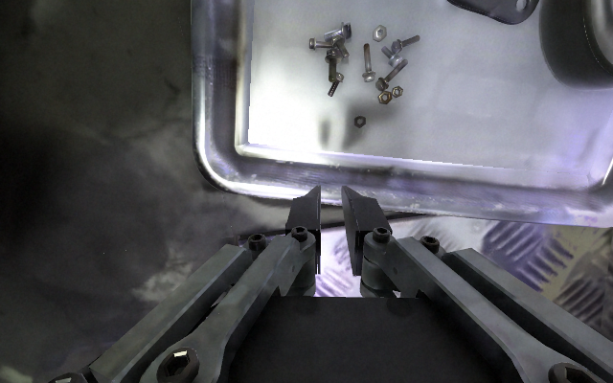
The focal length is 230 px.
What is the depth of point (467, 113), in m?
0.162
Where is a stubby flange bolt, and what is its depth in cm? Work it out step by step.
Location: (344, 33)
Edge pixels: (324, 34), (351, 30)
Apparent span = sqrt((351 - 324)**2 + (34 - 30)**2) = 27 px
True span ~ 1.7 cm
Depth = focal length * true span / apparent span = 230 * 1.7 / 27 = 14.5 cm
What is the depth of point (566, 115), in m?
0.160
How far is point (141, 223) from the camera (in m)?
0.197
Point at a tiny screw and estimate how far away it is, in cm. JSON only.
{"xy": [381, 82], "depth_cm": 15.3}
